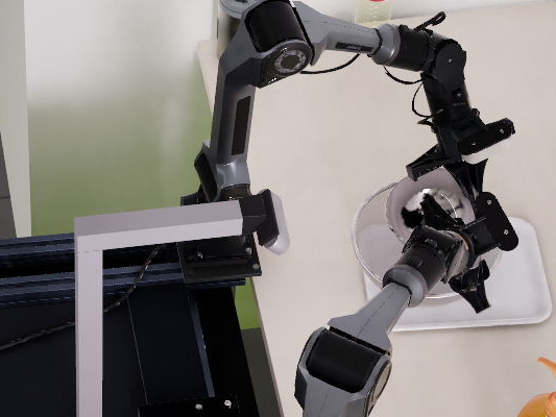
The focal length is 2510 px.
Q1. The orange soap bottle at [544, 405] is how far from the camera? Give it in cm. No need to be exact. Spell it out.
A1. Three hundred twenty-two centimetres.

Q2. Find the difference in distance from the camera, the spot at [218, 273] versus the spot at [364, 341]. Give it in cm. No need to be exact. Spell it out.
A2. Sixty-two centimetres.

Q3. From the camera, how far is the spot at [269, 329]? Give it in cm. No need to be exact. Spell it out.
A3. Three hundred fifty-three centimetres.

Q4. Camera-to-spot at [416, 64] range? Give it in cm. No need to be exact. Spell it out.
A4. Three hundred thirty-seven centimetres.

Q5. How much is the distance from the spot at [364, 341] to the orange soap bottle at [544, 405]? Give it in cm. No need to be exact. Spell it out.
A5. Thirty-eight centimetres.

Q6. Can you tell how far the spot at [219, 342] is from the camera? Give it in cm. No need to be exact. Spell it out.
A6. Three hundred fifty-five centimetres.

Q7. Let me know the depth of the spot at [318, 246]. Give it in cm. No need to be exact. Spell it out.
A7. Three hundred sixty-four centimetres.

